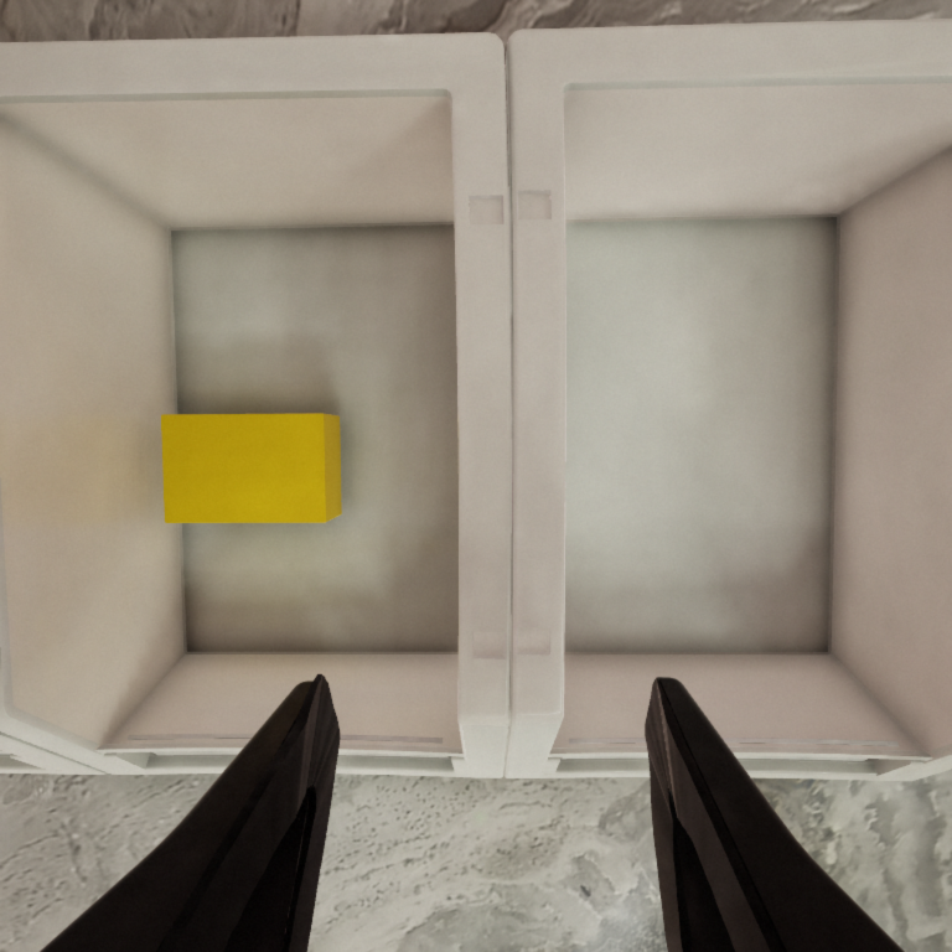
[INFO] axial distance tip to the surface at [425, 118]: 9.2 centimeters
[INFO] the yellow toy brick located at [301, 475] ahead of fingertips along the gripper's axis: 8.5 centimeters
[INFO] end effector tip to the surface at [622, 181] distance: 14.2 centimeters
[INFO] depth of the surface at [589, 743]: 16.3 centimeters
